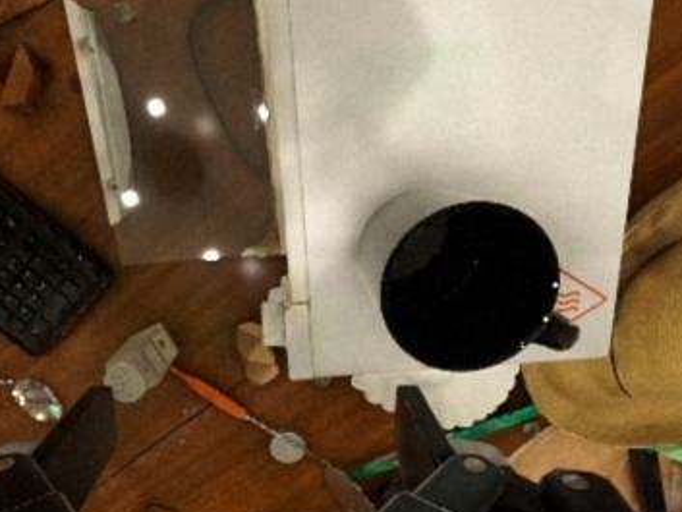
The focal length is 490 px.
Tell me if pixel x=153, y=433 is farther away than the black keyboard near x=4, y=244. Return JSON.
Answer: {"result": true}
What's the distance between the black keyboard near x=4, y=244 and pixel x=153, y=433, in centimeters? Return JSON.
Answer: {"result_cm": 27}
How far away from the viewer does pixel x=2, y=435 sit, in centimeters? Return JSON.
Answer: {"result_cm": 54}
